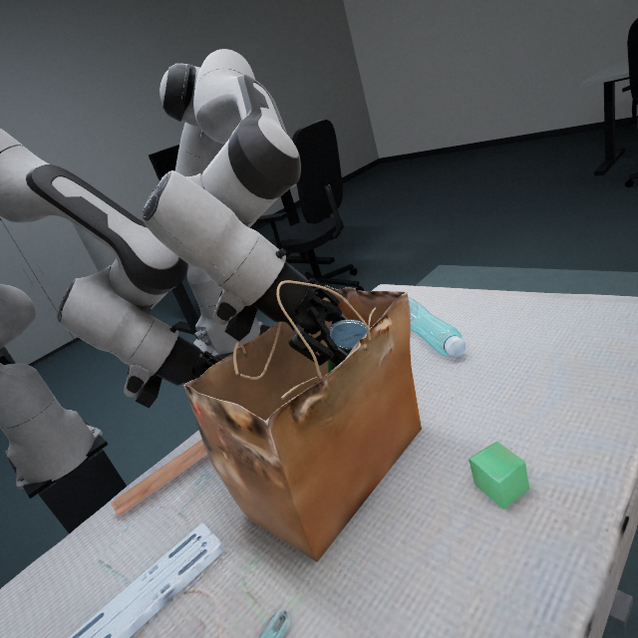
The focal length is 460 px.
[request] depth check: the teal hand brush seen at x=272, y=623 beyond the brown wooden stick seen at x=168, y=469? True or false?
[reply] False.
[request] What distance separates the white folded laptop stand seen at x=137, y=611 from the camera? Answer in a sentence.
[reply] The distance from the camera to the white folded laptop stand seen at x=137, y=611 is 61.1 cm.
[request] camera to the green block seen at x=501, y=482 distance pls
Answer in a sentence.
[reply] The distance between the lens and the green block seen at x=501, y=482 is 58.6 cm.
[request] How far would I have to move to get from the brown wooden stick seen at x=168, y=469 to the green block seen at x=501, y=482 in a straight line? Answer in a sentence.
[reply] The estimated distance from the green block seen at x=501, y=482 to the brown wooden stick seen at x=168, y=469 is 56.9 cm.
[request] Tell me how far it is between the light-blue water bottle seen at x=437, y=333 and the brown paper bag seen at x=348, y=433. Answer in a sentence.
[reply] The distance separating the light-blue water bottle seen at x=437, y=333 and the brown paper bag seen at x=348, y=433 is roughly 39.2 cm.
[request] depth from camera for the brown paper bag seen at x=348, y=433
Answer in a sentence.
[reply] In this image, the depth of the brown paper bag seen at x=348, y=433 is roughly 60.6 cm.
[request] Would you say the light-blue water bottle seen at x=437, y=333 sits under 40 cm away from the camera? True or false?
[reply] False.
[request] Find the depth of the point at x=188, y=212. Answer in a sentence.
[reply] The camera sees the point at x=188, y=212 at a depth of 53.8 cm.
